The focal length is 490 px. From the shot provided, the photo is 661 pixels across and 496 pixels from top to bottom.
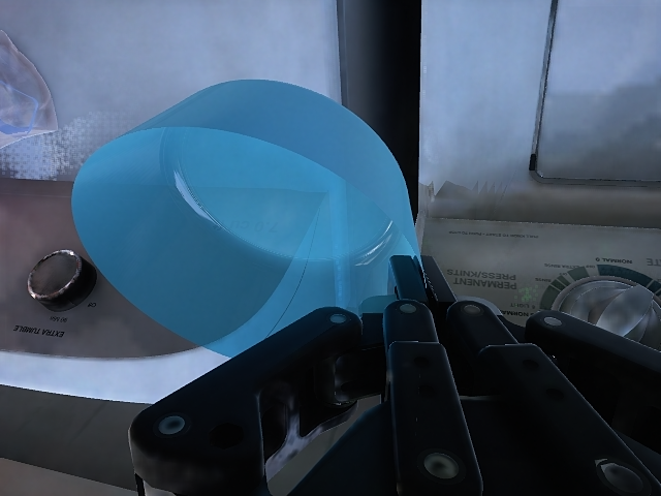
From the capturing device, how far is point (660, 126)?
13.32 inches

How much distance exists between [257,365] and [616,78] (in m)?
0.340

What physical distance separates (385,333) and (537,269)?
0.869ft

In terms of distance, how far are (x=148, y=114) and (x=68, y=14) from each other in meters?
0.100

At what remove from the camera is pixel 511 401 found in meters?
0.091

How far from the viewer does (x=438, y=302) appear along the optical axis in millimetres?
134

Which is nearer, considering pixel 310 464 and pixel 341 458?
pixel 341 458

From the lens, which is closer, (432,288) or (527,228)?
(432,288)

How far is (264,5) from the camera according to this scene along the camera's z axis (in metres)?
0.371

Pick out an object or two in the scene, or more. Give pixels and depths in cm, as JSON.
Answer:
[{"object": "dryer knob", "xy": [50, 287], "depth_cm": 40.2}]

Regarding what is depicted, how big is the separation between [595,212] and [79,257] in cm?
41.9

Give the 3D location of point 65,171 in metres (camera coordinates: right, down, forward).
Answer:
(-0.272, -0.079, 0.504)

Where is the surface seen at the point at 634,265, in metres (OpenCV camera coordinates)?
(0.208, 0.012, 0.335)

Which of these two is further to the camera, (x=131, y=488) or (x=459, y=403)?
(x=131, y=488)

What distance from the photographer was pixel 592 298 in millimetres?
320

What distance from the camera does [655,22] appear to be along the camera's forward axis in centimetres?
30.9

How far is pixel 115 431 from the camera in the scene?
63.8 centimetres

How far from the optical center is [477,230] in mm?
377
